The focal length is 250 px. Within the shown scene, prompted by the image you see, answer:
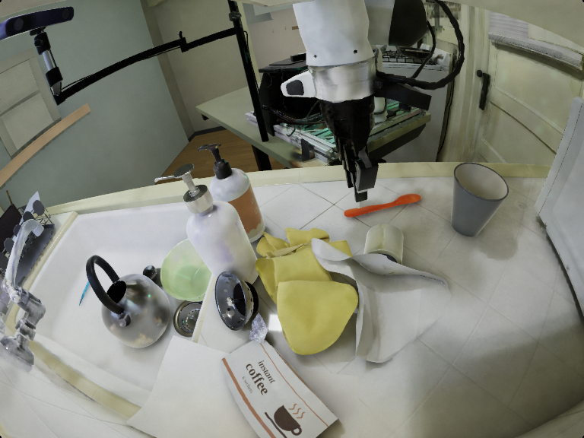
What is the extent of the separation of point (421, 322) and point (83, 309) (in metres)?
0.93

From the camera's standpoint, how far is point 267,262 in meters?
0.34

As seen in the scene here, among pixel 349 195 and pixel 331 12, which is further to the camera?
pixel 349 195

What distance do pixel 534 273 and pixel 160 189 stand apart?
0.87 meters

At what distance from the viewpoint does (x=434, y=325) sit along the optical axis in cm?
27.1

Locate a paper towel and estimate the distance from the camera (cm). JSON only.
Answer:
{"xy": [411, 298], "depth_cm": 30.7}

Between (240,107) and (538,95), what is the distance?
148.5 centimetres

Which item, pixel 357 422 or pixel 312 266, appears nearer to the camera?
pixel 357 422

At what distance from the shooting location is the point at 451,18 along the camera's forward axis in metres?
0.23

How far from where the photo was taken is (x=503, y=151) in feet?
3.43

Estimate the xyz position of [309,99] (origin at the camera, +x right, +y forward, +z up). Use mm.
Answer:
(58, 786, 405)

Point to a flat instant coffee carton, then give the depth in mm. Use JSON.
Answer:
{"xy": [270, 380], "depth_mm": 246}

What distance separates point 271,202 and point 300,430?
411 mm

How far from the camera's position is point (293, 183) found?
547mm

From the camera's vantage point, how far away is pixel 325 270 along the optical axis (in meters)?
0.33

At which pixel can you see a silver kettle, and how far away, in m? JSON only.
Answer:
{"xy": [149, 306], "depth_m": 0.481}

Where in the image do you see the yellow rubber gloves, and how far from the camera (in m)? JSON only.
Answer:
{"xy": [309, 290], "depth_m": 0.294}

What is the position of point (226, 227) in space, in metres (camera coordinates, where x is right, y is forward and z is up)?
(-0.078, 0.295, -0.011)

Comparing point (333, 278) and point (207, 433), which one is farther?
point (333, 278)

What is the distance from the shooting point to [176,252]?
619mm

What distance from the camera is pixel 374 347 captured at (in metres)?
0.26

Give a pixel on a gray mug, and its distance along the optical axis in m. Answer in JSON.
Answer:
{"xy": [482, 187], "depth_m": 0.347}

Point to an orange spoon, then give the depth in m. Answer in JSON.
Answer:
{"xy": [352, 211], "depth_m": 0.443}
